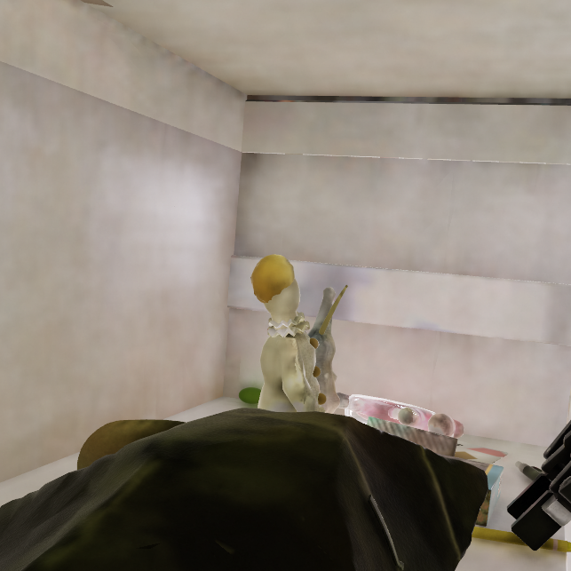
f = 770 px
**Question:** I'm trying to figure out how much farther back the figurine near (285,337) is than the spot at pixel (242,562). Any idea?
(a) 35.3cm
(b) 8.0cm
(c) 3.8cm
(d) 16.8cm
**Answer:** d

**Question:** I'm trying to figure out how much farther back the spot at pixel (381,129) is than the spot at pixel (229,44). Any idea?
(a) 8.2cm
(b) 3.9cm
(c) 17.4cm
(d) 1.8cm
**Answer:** c

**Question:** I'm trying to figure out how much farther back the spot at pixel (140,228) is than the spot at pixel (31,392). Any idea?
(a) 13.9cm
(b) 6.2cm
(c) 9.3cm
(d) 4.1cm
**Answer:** a

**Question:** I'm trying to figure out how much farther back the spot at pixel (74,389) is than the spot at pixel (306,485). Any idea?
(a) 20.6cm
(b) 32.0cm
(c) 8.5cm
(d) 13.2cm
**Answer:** b

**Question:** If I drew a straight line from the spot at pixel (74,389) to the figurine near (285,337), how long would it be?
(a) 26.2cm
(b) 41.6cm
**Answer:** a

